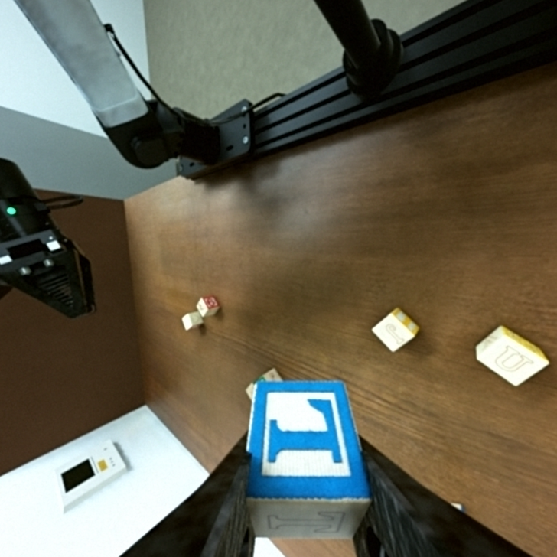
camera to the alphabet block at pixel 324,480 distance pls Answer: 5.2 cm
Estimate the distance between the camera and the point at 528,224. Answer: 18.4 cm
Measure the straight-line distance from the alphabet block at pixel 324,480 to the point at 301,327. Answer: 30.0 cm
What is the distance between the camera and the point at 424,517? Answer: 3.7 cm
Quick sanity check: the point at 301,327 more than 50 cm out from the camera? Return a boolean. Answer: false
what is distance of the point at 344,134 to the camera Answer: 27.4 cm
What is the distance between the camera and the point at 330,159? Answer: 28.9 cm
